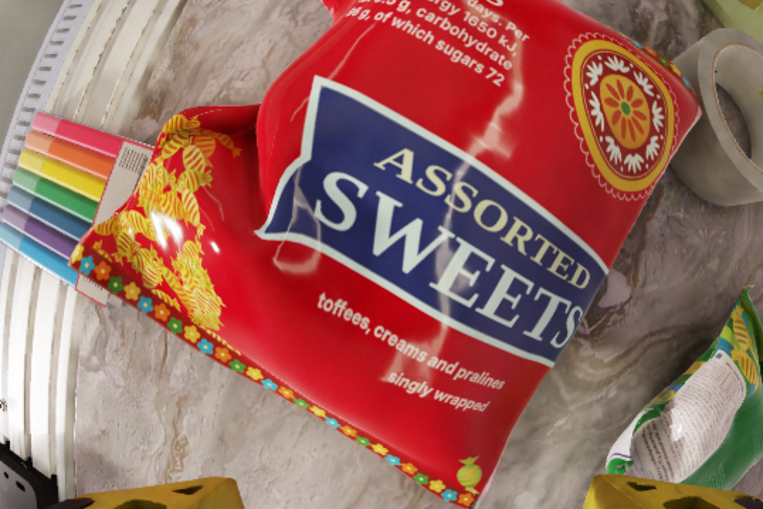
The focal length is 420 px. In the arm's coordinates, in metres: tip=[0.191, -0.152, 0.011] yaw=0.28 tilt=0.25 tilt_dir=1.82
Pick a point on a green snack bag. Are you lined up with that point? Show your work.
Green snack bag: pixel (718, 448)
Spot straight below the gripper: (410, 418)
Error right in the picture ≈ 0.161 m
Error up in the picture ≈ -0.032 m
Picture right, in the arm's axes = (cos(yaw), sin(yaw)) = (cos(0.28), sin(0.28)) = (0.961, 0.276)
Picture up, in the arm's axes = (-sin(yaw), cos(yaw)) = (-0.276, 0.961)
Move = error right · picture right + error up · picture up = 0.161 · (0.961, 0.276) + (-0.032) · (-0.276, 0.961) = (0.164, 0.014) m
Goal = tip + move = (0.191, -0.152) + (0.164, 0.014) = (0.355, -0.138) m
Distance to move = √(0.164² + 0.014²) = 0.165 m
Lined up (within 0.02 m)? 0.165 ≥ 0.02, so no
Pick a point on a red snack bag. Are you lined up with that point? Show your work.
Red snack bag: pixel (417, 329)
Spot straight below the gripper: (410, 418)
Error right in the picture ≈ 0.002 m
Error up in the picture ≈ 0.035 m
Picture right, in the arm's axes = (cos(yaw), sin(yaw)) = (cos(0.28), sin(0.28)) = (0.961, 0.276)
Picture up, in the arm's axes = (-sin(yaw), cos(yaw)) = (-0.276, 0.961)
Move = error right · picture right + error up · picture up = 0.002 · (0.961, 0.276) + 0.035 · (-0.276, 0.961) = (-0.008, 0.034) m
Goal = tip + move = (0.191, -0.152) + (-0.008, 0.034) = (0.183, -0.118) m
Distance to move = √((-0.008)² + 0.034²) = 0.035 m
Lined up (within 0.02 m)? 0.035 ≥ 0.02, so no
